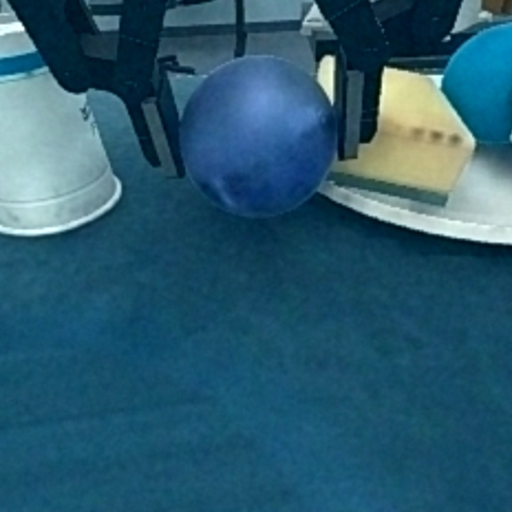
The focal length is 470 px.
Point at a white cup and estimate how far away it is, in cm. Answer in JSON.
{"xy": [20, 179], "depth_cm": 21.6}
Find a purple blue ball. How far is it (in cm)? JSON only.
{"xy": [254, 107], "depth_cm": 15.8}
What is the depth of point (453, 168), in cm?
20.6
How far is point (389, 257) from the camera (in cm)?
20.0
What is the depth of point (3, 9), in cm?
56.6
